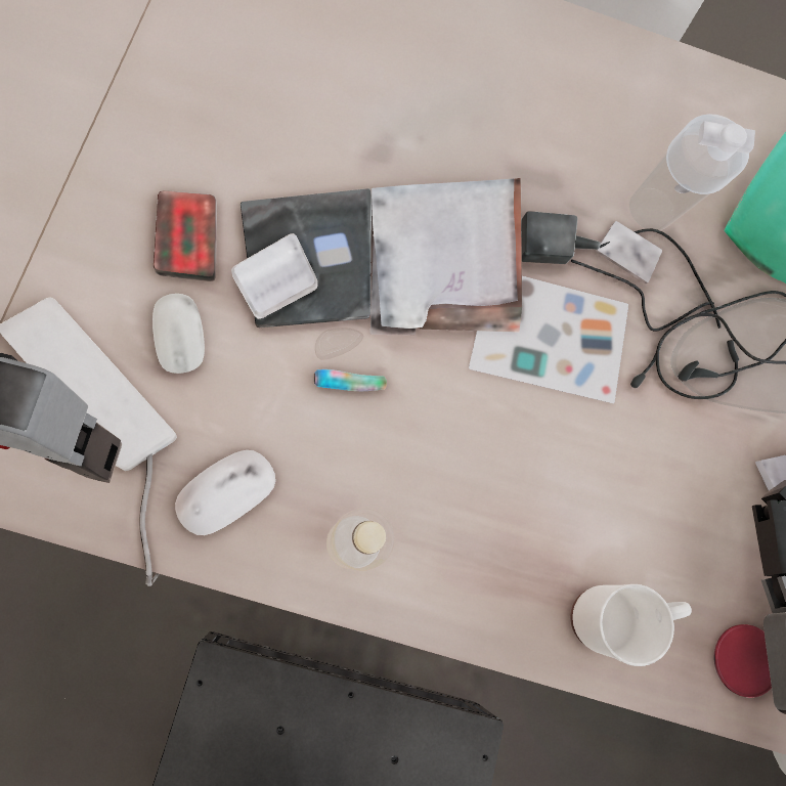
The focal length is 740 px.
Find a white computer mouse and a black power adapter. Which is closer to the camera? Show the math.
White computer mouse: at (226, 503), depth ~ 87.2 cm
Black power adapter: at (556, 230), depth ~ 101.7 cm
Depths: 87.2 < 101.7
Answer: white computer mouse
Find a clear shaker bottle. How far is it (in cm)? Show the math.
Location: (655, 190)
Endpoints: (644, 180), (681, 215)
Size in pixels = sqrt((681 - 644)**2 + (215 - 180)**2) = 51 px
Real size ~ 7.1 cm
Distance from the camera = focal length * real size / size in pixels = 740 * 7.1 / 51 = 103.0 cm
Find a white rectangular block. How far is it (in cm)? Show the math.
Location: (277, 284)
Endpoints: (242, 294), (307, 259)
Size in pixels = sqrt((307 - 242)**2 + (294 - 259)**2) = 74 px
Real size ~ 9.5 cm
Distance from the camera = focal length * real size / size in pixels = 740 * 9.5 / 74 = 95.0 cm
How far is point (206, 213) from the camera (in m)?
0.966
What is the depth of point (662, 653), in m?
0.824
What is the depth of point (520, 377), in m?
0.990
